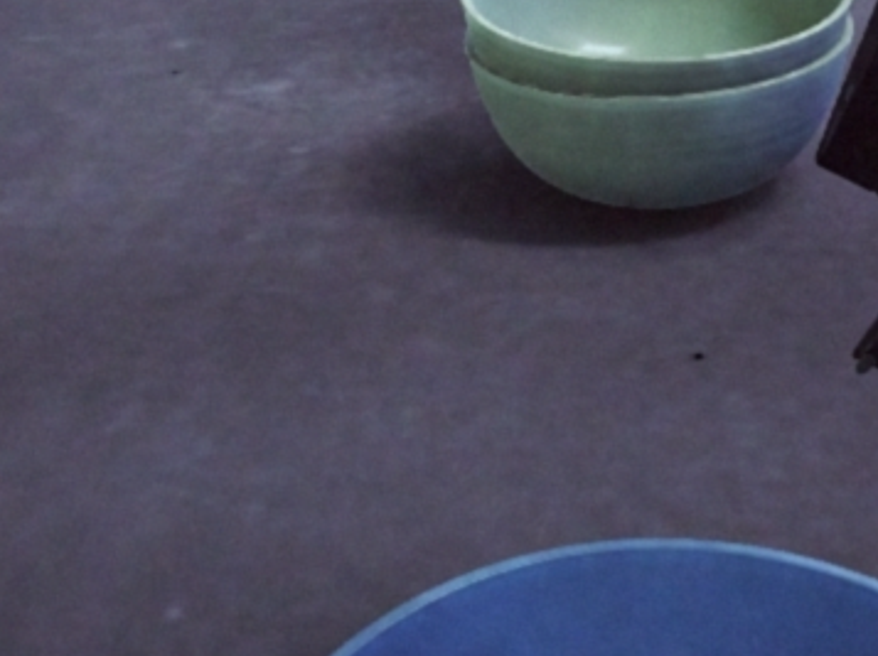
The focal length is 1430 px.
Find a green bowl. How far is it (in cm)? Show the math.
Location: (652, 133)
Opposite edges: (492, 120), (828, 109)
Span in the image = sqrt((828 - 492)^2 + (120 - 109)^2) = 336 px
Real span ≈ 11.0 cm
Distance from the camera = focal length * real span / span in the image = 1430 * 11.0 / 336 = 46.8 cm
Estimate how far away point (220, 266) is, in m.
0.487
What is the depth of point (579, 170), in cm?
46.9
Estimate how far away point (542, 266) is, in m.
0.467
